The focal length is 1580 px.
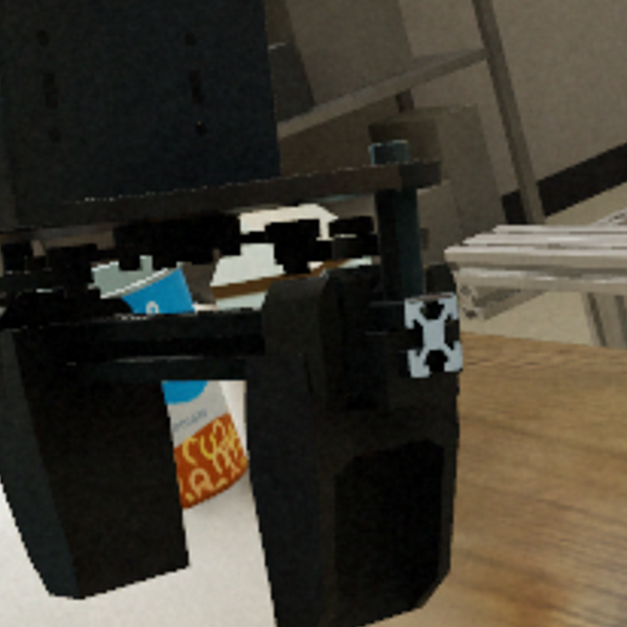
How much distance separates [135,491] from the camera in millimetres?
267

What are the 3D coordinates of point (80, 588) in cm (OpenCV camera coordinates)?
(-3.9, 4.6, 25.7)

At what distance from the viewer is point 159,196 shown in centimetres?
21.5

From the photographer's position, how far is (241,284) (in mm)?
523

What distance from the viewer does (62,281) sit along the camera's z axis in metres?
0.247

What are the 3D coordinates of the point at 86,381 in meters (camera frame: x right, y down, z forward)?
(-0.037, 0.011, 0.257)

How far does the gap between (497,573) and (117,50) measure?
0.254 metres

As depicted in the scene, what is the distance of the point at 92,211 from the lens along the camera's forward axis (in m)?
0.213

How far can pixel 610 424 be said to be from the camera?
52.5 centimetres

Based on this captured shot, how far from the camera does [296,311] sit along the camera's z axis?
0.208 metres

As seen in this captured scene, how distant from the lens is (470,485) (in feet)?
1.665

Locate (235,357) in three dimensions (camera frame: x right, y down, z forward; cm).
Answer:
(-1.1, 0.6, 23.0)

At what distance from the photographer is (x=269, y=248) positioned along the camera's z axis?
0.511 meters
